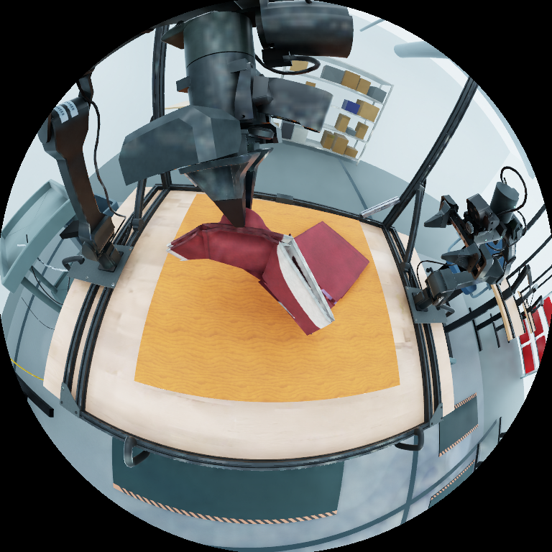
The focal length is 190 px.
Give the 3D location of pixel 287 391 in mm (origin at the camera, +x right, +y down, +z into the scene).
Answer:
(19, 182, 264)

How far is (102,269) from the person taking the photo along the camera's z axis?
34.7 cm

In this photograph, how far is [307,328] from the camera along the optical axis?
0.215 metres

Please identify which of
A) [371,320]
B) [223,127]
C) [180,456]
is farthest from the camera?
[371,320]

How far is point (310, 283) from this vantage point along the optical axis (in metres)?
0.184

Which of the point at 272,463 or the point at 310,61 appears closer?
the point at 310,61

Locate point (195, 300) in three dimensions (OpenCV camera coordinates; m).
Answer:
(-0.141, 0.044, 0.316)

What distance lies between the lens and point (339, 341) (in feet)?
1.070

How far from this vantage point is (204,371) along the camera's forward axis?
25.6 cm

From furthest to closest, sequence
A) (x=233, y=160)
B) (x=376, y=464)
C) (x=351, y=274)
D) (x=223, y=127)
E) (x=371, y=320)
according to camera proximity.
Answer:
1. (x=376, y=464)
2. (x=351, y=274)
3. (x=371, y=320)
4. (x=233, y=160)
5. (x=223, y=127)

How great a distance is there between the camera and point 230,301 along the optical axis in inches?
12.95

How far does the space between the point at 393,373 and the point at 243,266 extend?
35.7cm

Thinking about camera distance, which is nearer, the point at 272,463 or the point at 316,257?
the point at 272,463

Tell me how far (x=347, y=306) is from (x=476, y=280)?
453mm

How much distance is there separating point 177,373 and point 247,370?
11.3 centimetres

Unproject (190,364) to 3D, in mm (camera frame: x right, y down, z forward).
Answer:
(-133, 137, 257)

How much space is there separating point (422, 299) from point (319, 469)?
3.643 ft

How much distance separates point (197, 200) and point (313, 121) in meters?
0.445

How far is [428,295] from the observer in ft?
1.441

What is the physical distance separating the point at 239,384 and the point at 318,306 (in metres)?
0.184

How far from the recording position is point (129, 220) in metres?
0.460

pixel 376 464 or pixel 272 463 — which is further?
pixel 376 464

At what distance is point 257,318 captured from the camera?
32.2 centimetres
